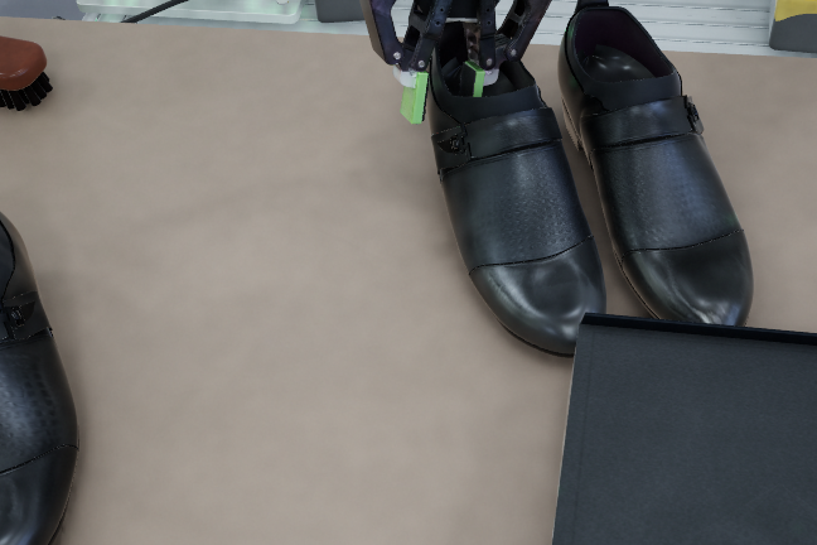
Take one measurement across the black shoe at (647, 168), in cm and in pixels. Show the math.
True size ≈ 8.4 cm
Endpoints: (597, 187), (707, 146)
Size in pixels = √((707 - 597)² + (187 - 146)²) = 117 px
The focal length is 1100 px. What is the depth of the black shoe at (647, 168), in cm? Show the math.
Distance = focal length × true size / size in pixels = 1100 × 8.4 / 117 = 79.0 cm
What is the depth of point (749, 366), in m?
0.61
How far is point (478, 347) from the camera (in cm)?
72.1
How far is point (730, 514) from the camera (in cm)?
52.3
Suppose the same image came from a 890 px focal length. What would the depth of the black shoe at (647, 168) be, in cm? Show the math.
Distance = focal length × true size / size in pixels = 890 × 8.4 / 117 = 63.9 cm
